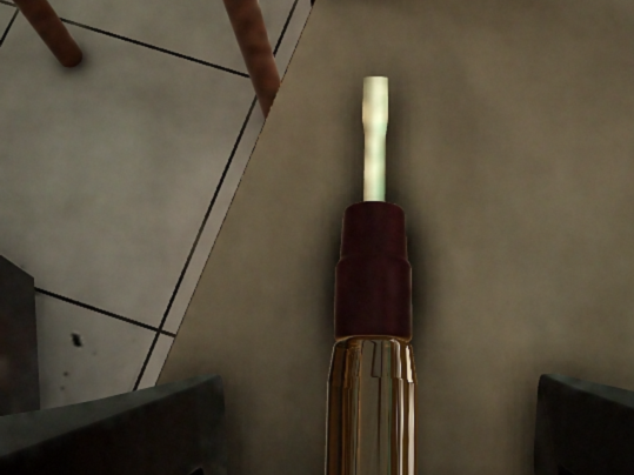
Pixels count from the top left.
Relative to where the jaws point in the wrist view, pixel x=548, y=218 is 21 mm up.
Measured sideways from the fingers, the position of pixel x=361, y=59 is 3 mm left.
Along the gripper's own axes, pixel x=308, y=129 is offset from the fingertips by 12 mm left, 33 mm up and 35 mm forward.
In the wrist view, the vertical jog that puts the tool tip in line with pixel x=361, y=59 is 44 mm up.
